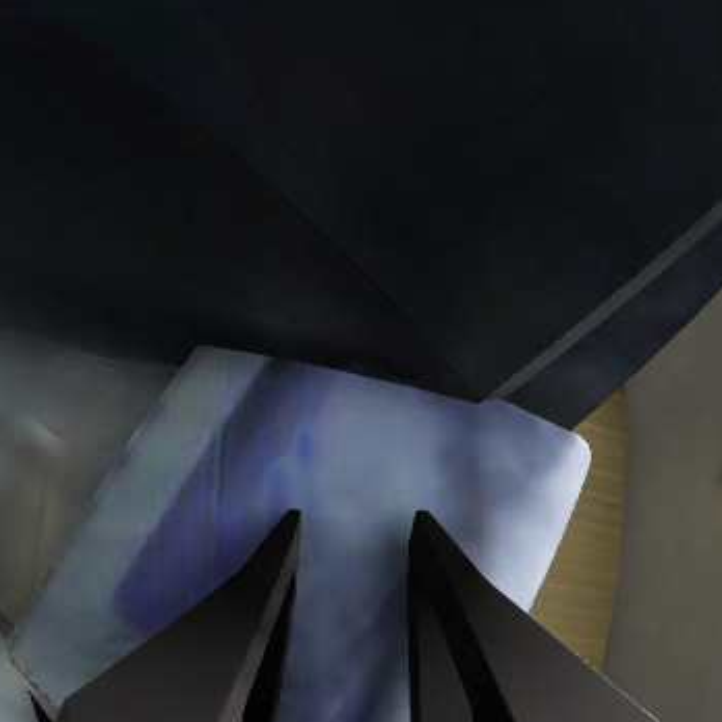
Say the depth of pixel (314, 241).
3.5in
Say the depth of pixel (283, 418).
5.0in
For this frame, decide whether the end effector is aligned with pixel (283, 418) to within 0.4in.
no
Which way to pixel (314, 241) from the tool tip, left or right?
left
